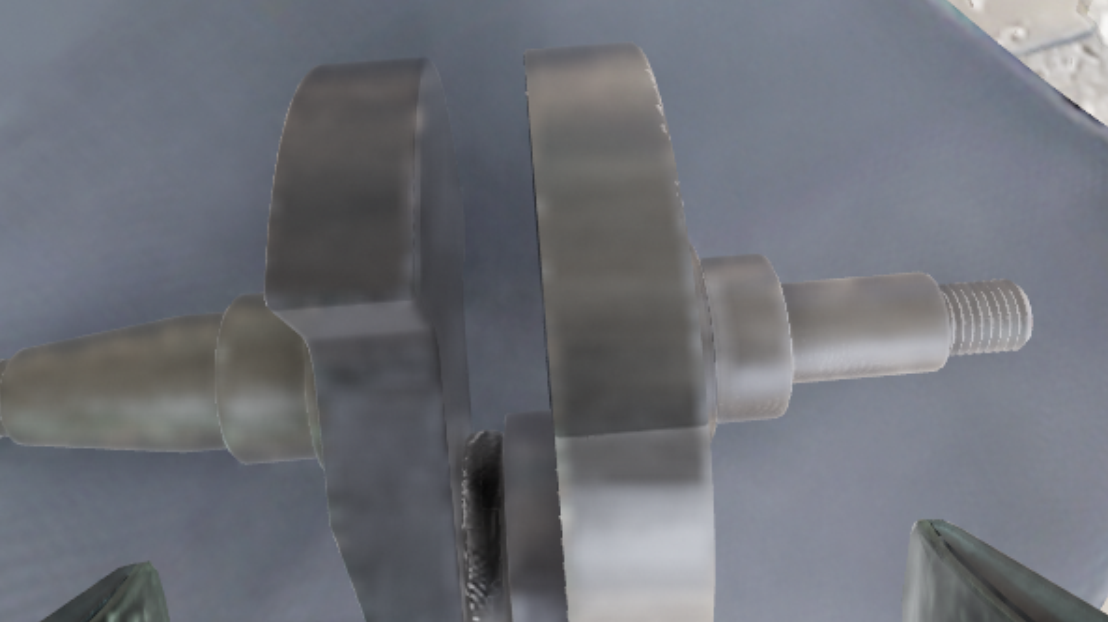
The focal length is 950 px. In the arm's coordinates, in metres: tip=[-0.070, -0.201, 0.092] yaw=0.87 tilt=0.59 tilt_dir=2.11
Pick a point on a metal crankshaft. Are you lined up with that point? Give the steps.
Metal crankshaft: pixel (722, 346)
Going straight down, the gripper lands at: (462, 525)
Error right in the image ≈ 0.038 m
Error up in the image ≈ 0.024 m
Image right, in the arm's axes = (cos(yaw), sin(yaw)) = (cos(0.87), sin(0.87)) = (0.645, 0.764)
Image up, in the arm's axes = (-sin(yaw), cos(yaw)) = (-0.764, 0.645)
Move = error right * image right + error up * image up = 0.038 * (0.645, 0.764) + 0.024 * (-0.764, 0.645) = (0.006, 0.045) m
New position = tip + move = (-0.070, -0.201) + (0.006, 0.045) = (-0.064, -0.156) m
Distance to move = sqrt(0.006^2 + 0.045^2) = 0.045 m
Lined up (within 0.02 m)? 0.045 >= 0.02, so no
